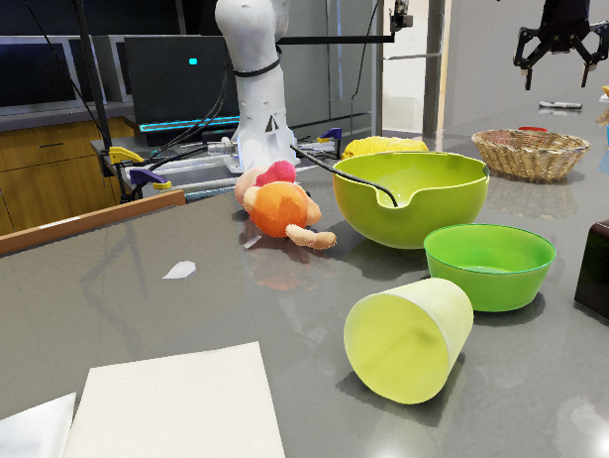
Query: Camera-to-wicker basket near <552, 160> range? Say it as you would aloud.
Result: Thirty inches
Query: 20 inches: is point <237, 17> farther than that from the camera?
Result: Yes
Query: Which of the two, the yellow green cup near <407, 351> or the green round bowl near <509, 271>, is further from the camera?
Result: The green round bowl
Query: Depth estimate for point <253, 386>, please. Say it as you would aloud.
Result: Thirteen inches
